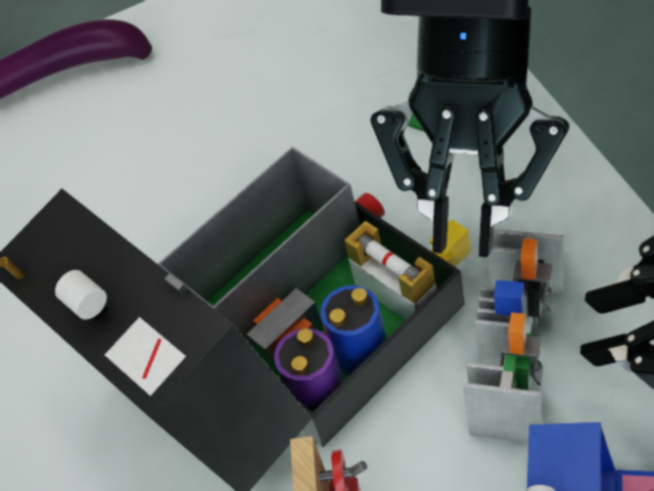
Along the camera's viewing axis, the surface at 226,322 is 71.2 centimeters out.
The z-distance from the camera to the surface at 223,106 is 113.0 centimeters.
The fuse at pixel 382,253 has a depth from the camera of 91.0 centimeters.
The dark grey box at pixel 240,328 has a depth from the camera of 92.2 centimeters.
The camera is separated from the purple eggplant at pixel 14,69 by 115.0 centimeters.
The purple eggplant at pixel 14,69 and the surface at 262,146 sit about 27.0 centimeters from each other.
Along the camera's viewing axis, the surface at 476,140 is 79.0 centimeters out.
